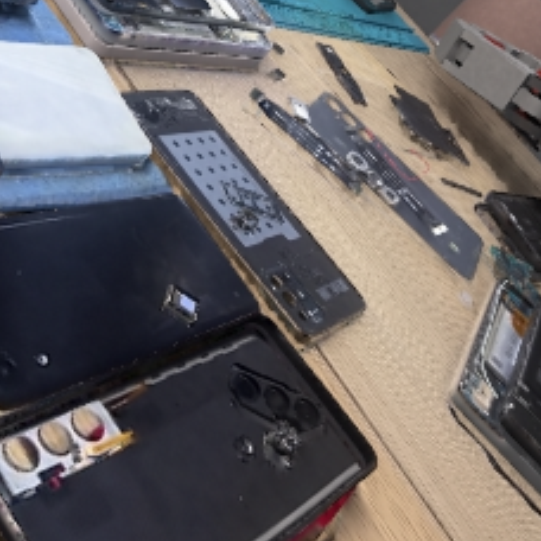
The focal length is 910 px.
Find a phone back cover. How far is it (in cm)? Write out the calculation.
Position in the image: (314, 285)
Endpoints: (151, 90), (339, 325)
Size in the image = sqrt((339 - 151)^2 + (325 - 90)^2) = 301 px
Real size: about 16.3 cm
Depth = focal length * real size / size in the image = 910 * 16.3 / 301 = 49.3 cm
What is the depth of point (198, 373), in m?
0.356
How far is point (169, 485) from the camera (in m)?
0.308
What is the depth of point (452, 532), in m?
0.404
